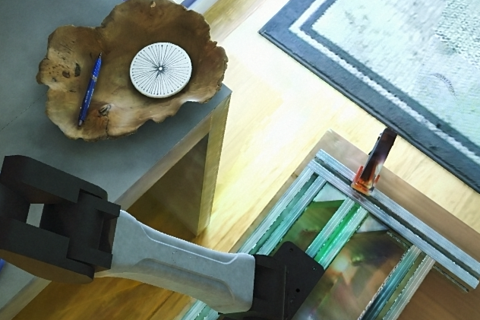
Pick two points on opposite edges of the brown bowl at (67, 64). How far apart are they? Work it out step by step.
True size ≈ 29.1 cm
Endpoints: (47, 99), (209, 35)
Size in the image = sqrt((209 - 47)^2 + (99 - 35)^2) = 174 px
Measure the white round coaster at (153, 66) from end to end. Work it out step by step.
True size ≈ 10.4 cm
Endpoints: (130, 70), (191, 70)
Size in the image = 191 - 130 = 61 px
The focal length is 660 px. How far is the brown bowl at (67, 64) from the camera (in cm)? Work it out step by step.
Distance from the camera = focal length * true size / size in the image = 660 * 29.1 / 174 = 110.4 cm
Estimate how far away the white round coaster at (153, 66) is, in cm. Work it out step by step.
Distance from the camera = focal length * true size / size in the image = 660 * 10.4 / 61 = 112.5 cm
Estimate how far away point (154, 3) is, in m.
1.14
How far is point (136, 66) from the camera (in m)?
1.11
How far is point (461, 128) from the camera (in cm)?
193.8
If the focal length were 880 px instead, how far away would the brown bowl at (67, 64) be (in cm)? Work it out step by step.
Distance from the camera = focal length * true size / size in the image = 880 * 29.1 / 174 = 147.2 cm
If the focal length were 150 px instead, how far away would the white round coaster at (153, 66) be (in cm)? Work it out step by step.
Distance from the camera = focal length * true size / size in the image = 150 * 10.4 / 61 = 25.6 cm
